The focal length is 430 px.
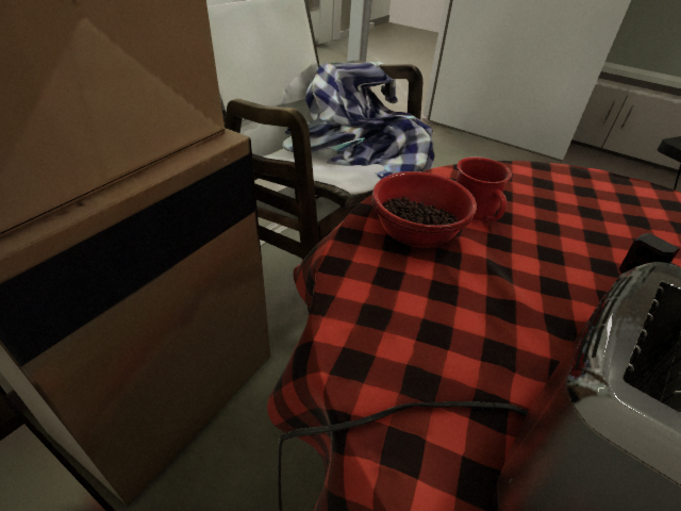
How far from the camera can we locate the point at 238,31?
121.8cm

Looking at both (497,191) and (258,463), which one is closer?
(497,191)

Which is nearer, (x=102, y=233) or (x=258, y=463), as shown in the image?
(x=102, y=233)

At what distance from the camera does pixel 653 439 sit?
25.8cm

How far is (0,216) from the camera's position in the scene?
607 millimetres

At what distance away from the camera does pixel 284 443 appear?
1.186 metres

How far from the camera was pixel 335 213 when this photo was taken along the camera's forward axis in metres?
1.184

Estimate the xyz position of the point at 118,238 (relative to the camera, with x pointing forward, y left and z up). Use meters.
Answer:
(0.735, 0.382, 0.028)

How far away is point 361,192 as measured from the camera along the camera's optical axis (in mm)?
1102

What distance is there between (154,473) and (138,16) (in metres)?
1.026

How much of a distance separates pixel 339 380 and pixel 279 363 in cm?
94.2

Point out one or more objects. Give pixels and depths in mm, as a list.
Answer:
- power cord (297, 431): 429 mm
- red bowl (444, 187): 730 mm
- red mug (486, 188): 711 mm

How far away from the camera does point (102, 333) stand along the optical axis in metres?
0.783

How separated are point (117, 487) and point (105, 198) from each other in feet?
2.264

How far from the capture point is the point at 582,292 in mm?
627

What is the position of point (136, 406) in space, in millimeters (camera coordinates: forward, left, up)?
(933, 445, -329)

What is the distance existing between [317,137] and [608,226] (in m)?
0.825

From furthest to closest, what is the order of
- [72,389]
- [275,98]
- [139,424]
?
[275,98] > [139,424] > [72,389]
